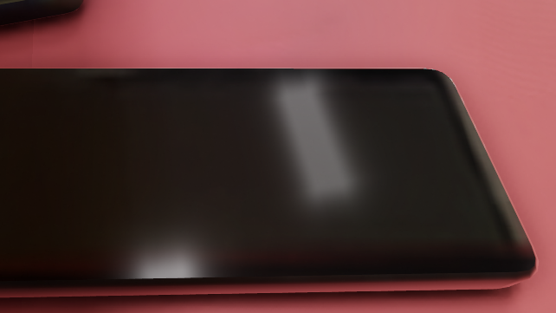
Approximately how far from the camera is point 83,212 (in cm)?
11.1

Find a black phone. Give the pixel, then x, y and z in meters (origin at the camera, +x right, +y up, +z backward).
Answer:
[213,186], at (-0.018, -0.008, -0.118)

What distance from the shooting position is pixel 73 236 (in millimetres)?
108

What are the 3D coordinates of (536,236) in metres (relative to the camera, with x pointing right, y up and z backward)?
(0.072, -0.022, -0.136)

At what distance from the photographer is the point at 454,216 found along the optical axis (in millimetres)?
120

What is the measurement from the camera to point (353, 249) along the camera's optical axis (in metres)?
0.113

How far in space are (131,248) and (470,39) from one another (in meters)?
0.140

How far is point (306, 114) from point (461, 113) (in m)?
0.045

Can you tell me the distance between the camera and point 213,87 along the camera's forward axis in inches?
5.31

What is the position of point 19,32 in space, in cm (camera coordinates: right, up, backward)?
(-10.0, 4.8, -15.8)

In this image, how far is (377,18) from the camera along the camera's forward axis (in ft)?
0.567

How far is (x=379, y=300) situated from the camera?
0.123 meters

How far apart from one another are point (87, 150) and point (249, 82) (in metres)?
0.053

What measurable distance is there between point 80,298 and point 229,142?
5.9 centimetres

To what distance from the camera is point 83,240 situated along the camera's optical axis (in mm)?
108
